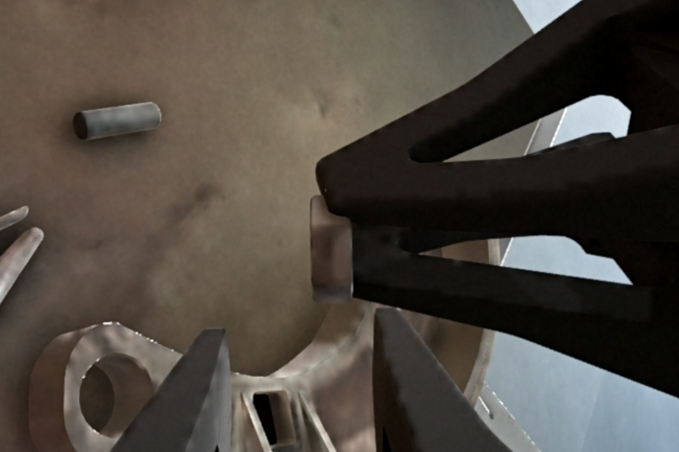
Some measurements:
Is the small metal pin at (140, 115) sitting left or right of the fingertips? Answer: Left.
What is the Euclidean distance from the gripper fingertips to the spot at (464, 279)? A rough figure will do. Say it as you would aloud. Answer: Four centimetres.
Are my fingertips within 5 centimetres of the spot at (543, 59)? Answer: Nope.
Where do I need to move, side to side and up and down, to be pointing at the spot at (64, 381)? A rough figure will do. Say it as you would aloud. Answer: Six centimetres left, nine centimetres down.
